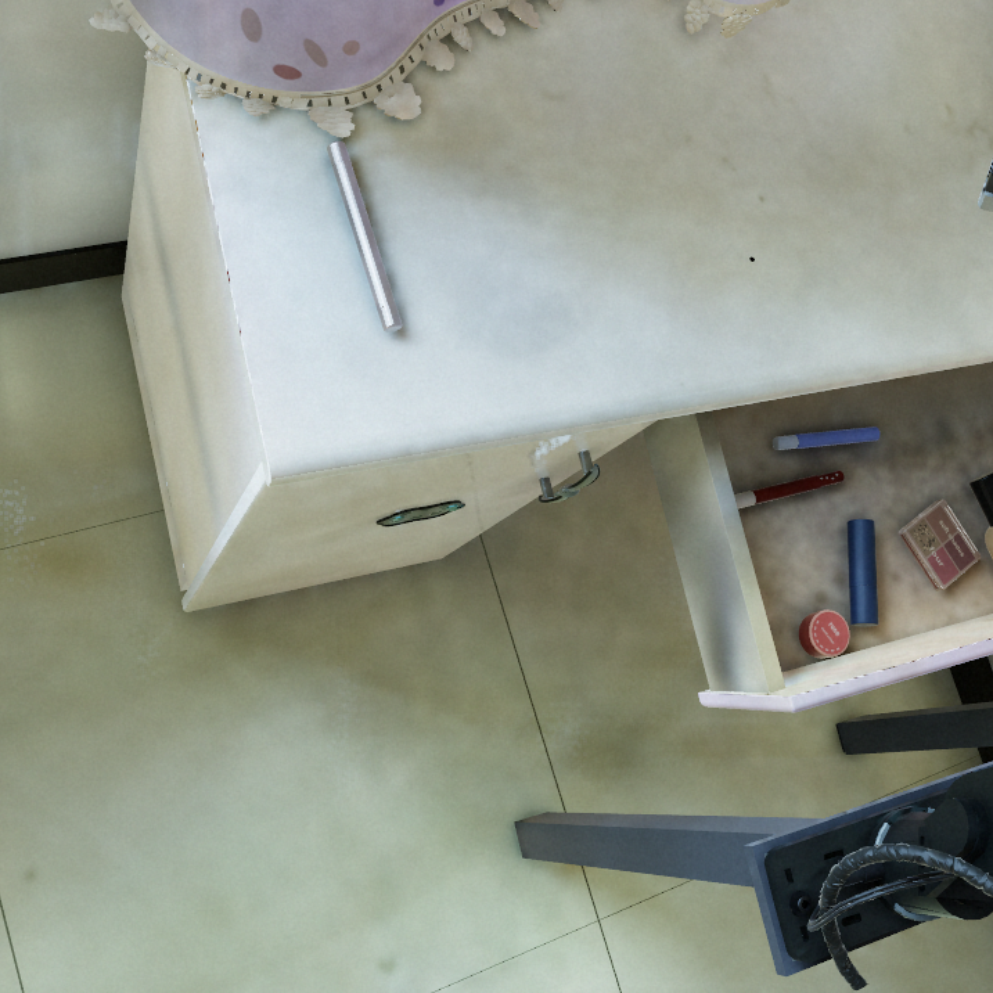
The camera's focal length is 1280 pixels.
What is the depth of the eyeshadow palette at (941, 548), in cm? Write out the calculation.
True size ≈ 6.2 cm
Opposite edges: (919, 514), (960, 576)
Apparent size = sqrt((960 - 919)^2 + (576 - 514)^2) = 74 px
Distance from the camera = focal length * true size / apparent size = 1280 * 6.2 / 74 = 107.2 cm
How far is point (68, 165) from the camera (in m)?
1.189
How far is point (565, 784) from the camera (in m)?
1.531
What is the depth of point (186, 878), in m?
1.352
